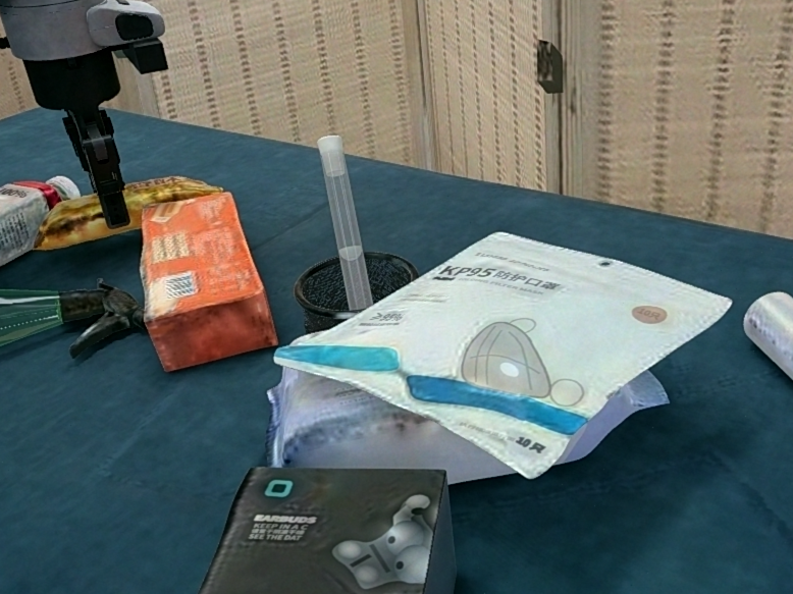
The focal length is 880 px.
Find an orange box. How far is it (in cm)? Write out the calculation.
Pixel: (202, 306)
Edges: (144, 290), (253, 264)
Size in pixels = √((253 − 144)² + (290 − 264)²) = 112 px
Physical size ≈ 8.8 cm
Depth = focal length × physical size ÷ size in pixels = 880 × 8.8 ÷ 112 = 69.1 cm
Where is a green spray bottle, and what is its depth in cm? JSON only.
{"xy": [34, 313], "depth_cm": 73.5}
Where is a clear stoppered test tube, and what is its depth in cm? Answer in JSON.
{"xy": [339, 173], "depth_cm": 66.3}
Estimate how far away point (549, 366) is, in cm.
50.5
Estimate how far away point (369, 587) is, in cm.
40.1
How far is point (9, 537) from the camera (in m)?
0.549
